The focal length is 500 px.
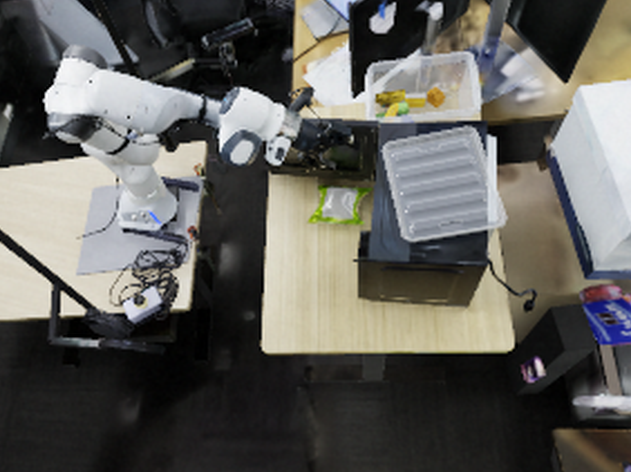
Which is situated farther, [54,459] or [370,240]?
[54,459]

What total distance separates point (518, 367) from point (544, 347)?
31.5 cm

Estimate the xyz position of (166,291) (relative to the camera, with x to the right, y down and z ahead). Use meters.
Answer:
(-0.511, 0.191, 1.650)

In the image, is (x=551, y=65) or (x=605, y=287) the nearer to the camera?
(x=605, y=287)

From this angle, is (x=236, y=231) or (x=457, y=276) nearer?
(x=457, y=276)

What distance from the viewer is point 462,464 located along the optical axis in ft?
6.753

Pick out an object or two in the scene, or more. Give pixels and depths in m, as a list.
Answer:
- clear plastic storage box lid (464, 195): 1.335 m
- microwave (399, 267): 1.287 m
- green noodle packet (341, 200): 1.616 m

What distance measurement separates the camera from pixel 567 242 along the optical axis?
195.5 cm

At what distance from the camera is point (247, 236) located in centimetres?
270.6

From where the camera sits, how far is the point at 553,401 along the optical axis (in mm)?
2170

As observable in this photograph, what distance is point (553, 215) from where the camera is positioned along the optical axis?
2.014 m

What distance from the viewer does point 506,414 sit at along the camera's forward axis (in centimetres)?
215.1

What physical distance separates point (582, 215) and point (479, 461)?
1.039 metres

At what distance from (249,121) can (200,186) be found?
73.7 centimetres

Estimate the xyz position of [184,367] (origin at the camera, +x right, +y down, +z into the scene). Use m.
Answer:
(-0.645, 0.648, 2.344)

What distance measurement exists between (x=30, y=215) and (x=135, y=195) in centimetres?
62.1

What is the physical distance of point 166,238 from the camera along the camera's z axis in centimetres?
172.9

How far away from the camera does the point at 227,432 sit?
7.118 feet
